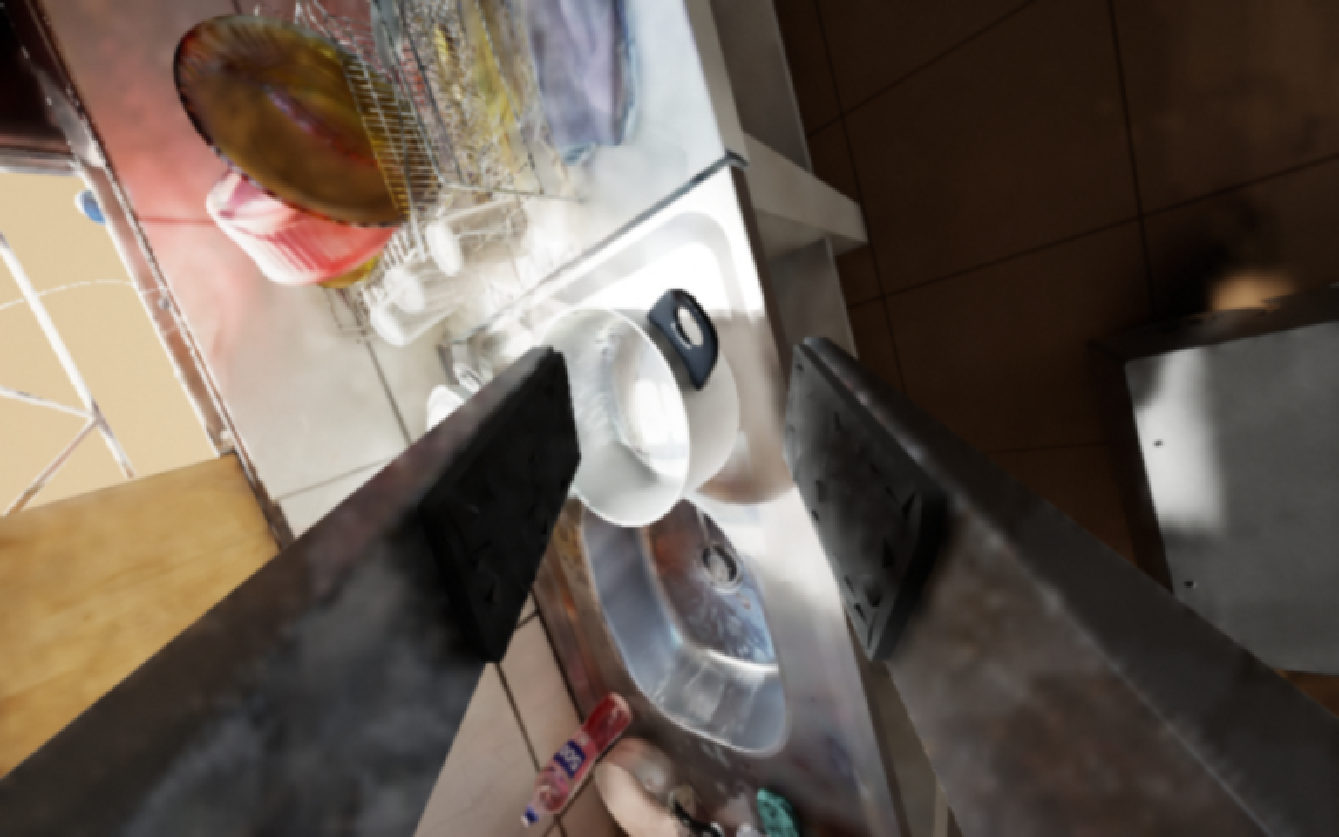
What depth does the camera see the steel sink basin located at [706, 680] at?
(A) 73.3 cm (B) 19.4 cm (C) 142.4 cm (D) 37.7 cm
(A)
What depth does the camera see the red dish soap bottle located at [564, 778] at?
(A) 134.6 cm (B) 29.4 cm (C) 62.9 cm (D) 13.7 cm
(C)
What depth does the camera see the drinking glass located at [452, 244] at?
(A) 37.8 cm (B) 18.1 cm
(A)
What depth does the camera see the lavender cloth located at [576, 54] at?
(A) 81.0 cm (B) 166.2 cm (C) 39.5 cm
(C)
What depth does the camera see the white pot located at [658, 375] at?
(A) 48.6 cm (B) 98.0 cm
(A)
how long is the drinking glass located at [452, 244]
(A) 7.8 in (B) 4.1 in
(B)
